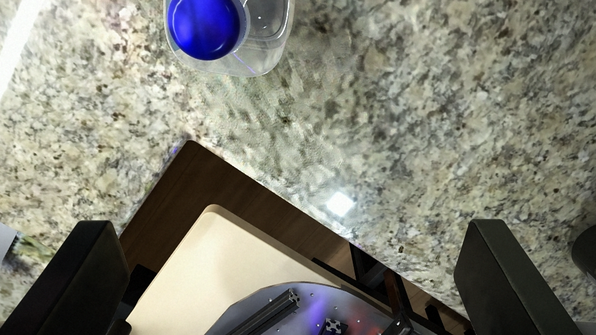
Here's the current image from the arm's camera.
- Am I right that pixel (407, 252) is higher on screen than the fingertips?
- No.
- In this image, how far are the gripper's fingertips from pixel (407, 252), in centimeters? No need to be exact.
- 34 cm.
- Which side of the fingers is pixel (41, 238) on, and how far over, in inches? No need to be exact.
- Left 11 in.
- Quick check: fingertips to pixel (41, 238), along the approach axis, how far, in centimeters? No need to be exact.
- 23 cm.
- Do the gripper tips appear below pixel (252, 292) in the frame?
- No.
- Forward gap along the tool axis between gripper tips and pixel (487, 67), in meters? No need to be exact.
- 0.24 m.
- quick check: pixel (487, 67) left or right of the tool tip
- Right.
